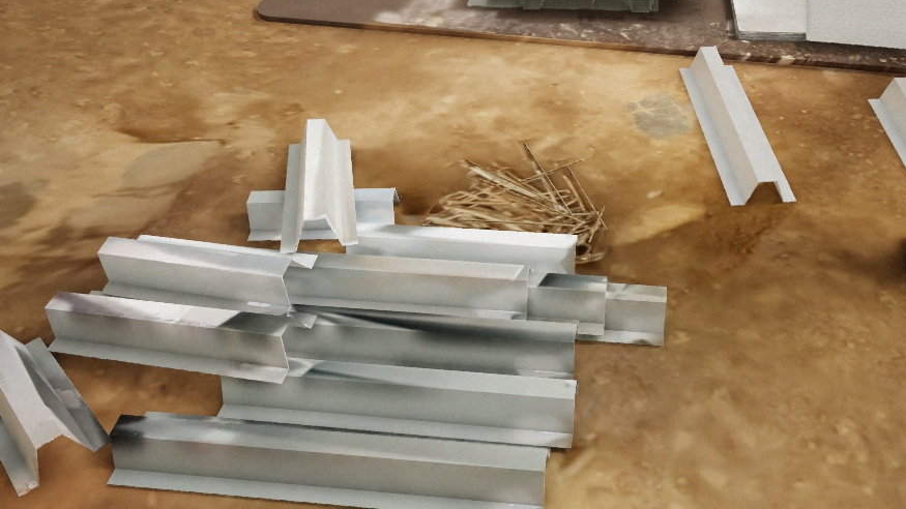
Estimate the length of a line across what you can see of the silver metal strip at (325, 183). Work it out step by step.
Physical span ≈ 7.7 cm
Endpoints: (285, 186), (353, 181)
Apparent span = √((353 − 285)² + (186 − 181)²) = 68 px
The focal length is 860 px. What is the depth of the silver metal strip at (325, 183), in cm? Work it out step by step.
Depth = focal length × physical span / apparent span = 860 × 7.7 / 68 = 97.4 cm
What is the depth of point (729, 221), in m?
0.98
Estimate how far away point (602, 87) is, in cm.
120.7
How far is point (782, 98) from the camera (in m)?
1.17
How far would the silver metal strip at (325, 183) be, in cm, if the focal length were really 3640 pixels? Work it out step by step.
Depth = focal length × physical span / apparent span = 3640 × 7.7 / 68 = 412.2 cm
